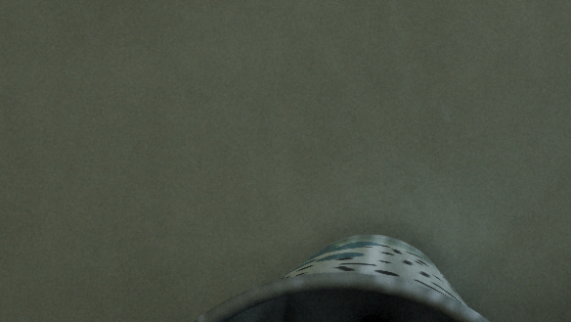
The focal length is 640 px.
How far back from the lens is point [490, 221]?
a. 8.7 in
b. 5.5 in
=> a.
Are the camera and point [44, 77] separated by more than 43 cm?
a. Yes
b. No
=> b.
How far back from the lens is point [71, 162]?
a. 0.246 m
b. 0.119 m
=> a.
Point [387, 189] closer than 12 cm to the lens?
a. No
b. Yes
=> a.
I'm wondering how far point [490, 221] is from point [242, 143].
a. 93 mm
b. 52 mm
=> a.
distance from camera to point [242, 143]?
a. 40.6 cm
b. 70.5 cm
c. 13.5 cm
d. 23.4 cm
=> d.
